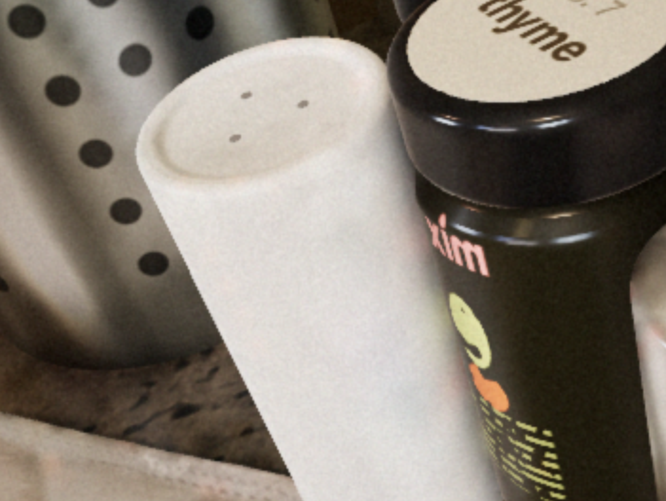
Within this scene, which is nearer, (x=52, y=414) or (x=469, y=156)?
(x=469, y=156)

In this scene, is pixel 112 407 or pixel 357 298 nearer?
pixel 357 298

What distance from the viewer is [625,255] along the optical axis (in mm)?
138

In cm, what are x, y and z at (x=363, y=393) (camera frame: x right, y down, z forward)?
(0.5, 2.1, 15.9)

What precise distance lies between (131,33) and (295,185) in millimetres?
86

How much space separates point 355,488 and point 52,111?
3.74 inches

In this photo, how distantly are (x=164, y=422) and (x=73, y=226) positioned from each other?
0.048 metres

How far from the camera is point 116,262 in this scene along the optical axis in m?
0.235

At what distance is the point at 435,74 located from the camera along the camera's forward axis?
0.454 feet

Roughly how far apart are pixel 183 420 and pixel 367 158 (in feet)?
0.384

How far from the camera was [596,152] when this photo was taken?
12.9 centimetres

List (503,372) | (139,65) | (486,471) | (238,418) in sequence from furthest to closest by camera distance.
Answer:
(238,418), (139,65), (486,471), (503,372)

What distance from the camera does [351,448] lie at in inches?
6.55

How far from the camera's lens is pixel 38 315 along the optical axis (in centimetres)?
25.1

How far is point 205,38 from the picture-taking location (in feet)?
0.709

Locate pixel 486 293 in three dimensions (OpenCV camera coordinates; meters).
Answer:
(0.021, 0.006, 0.148)

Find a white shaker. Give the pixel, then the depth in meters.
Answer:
(363, 325), 0.151 meters

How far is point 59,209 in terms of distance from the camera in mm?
225
